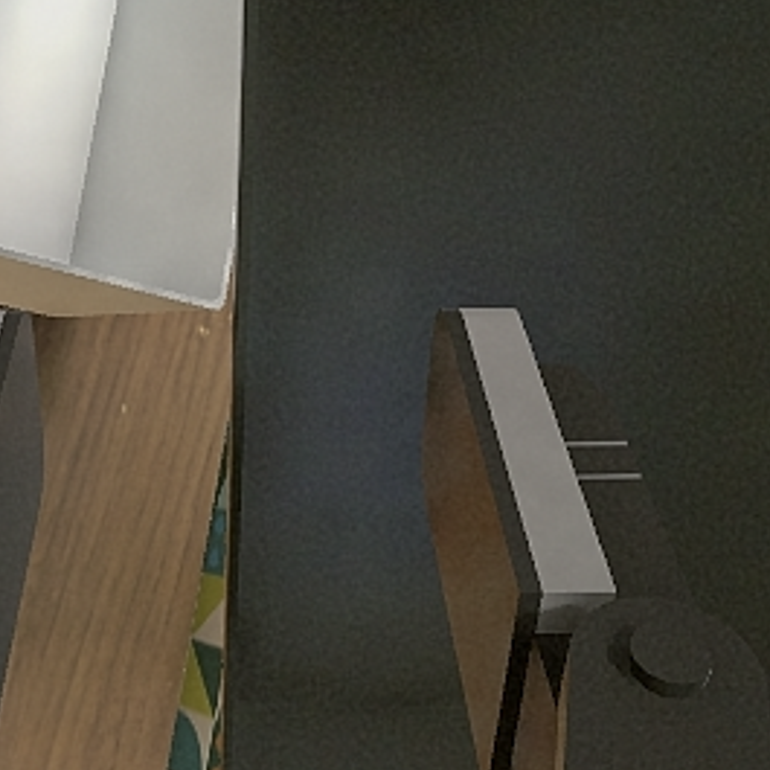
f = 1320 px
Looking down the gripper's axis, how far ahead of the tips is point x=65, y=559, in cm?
about 16.1 centimetres
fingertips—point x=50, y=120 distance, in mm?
about 245 millimetres
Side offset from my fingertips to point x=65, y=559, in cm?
left by 4.4 centimetres
